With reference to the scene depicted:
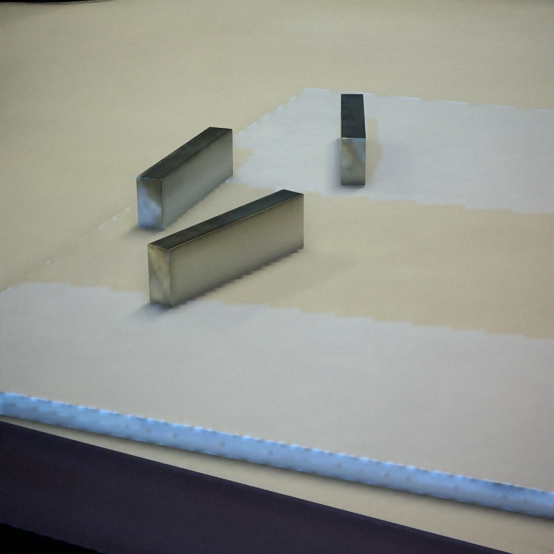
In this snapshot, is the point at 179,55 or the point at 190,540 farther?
the point at 179,55

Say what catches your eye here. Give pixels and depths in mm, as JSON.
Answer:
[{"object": "metal bar", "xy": [172, 259], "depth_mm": 381}]

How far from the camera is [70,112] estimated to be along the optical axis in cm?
59.5

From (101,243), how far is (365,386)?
0.401 ft

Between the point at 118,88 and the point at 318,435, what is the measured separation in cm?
34.4

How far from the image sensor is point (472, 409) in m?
0.330

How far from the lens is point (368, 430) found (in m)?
0.321

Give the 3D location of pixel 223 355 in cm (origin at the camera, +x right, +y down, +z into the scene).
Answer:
(-1.3, 1.9, 35.8)

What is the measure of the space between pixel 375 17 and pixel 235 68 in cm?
13.7

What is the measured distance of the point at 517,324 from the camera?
1.231 ft

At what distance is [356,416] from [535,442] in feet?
0.132

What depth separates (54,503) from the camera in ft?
1.117

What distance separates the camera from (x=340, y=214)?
456mm

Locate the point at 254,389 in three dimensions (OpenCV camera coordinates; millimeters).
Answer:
(-5, 26, 340)

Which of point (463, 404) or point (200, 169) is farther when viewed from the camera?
point (200, 169)

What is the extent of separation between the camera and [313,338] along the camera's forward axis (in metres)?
0.367

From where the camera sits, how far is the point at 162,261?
1.253 ft

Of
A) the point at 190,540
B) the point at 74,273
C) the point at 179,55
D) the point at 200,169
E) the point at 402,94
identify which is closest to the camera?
the point at 190,540
